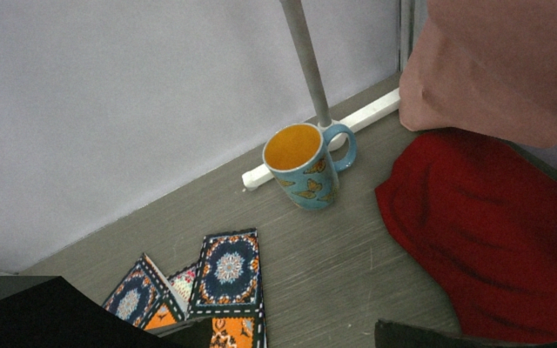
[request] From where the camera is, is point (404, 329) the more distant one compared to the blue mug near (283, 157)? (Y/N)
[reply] N.
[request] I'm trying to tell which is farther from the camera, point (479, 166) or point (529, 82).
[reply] point (479, 166)
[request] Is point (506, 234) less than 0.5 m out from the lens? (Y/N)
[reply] Y.
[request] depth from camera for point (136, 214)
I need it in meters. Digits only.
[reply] 0.543
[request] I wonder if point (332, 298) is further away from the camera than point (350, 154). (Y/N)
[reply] N.
